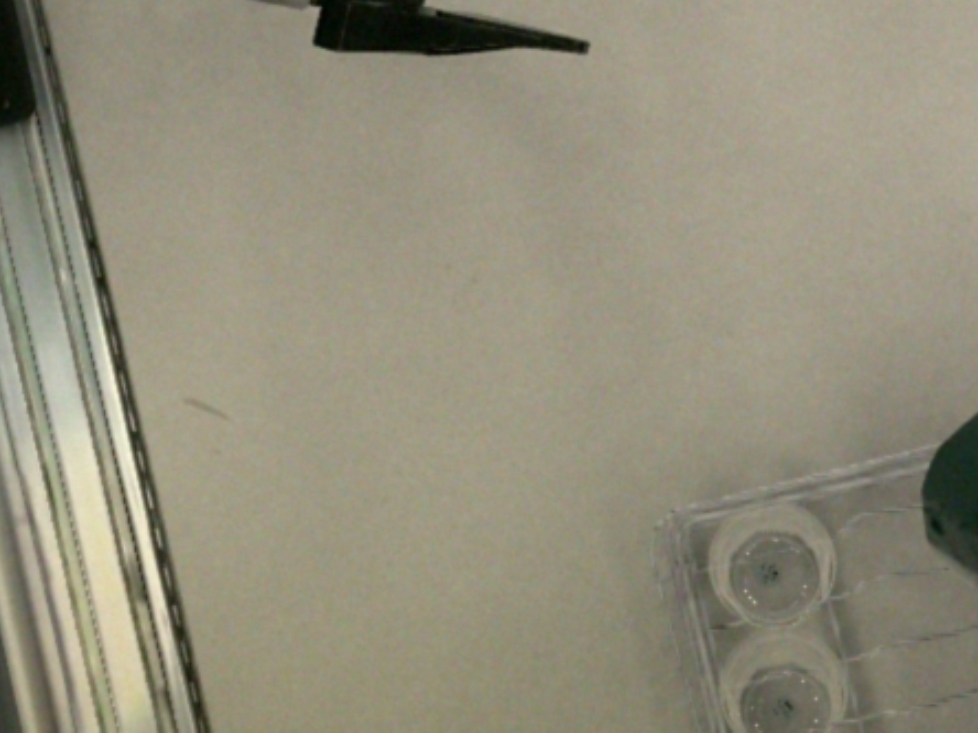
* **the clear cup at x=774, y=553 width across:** 2.4 inches
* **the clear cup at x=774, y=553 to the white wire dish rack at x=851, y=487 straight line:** 2.5 inches
